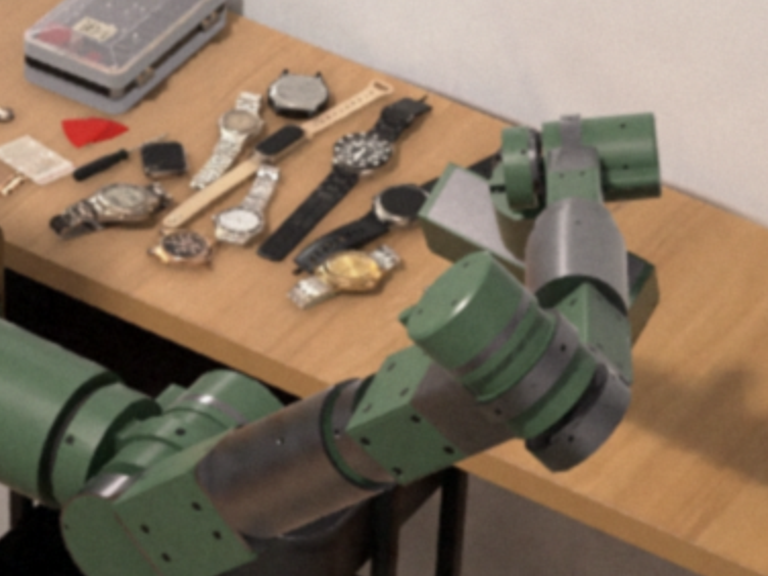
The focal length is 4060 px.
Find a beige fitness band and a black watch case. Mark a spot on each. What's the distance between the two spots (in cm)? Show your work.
Beige fitness band: at (303, 133), depth ≈ 313.6 cm
Black watch case: at (297, 92), depth ≈ 317.7 cm
Gap across the image ≈ 3.2 cm
Depth gap = 317.7 - 313.6 = 4.1 cm
Straight-line distance = √(gap across the image² + depth gap²) = √(3.2² + 4.1²) = 5.2 cm
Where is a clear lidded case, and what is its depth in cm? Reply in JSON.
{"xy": [117, 68], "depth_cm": 313.1}
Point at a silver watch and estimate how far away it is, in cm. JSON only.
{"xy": [227, 225], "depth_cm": 303.3}
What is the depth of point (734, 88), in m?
3.053
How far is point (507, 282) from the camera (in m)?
2.165
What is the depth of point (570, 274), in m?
2.299
